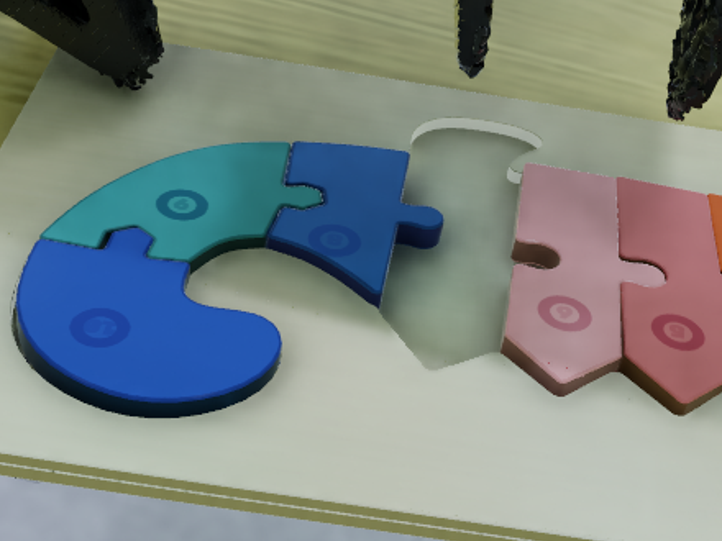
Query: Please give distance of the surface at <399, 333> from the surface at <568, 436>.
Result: 39 millimeters
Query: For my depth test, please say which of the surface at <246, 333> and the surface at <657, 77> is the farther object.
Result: the surface at <657, 77>
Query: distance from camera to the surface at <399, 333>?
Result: 231 millimeters
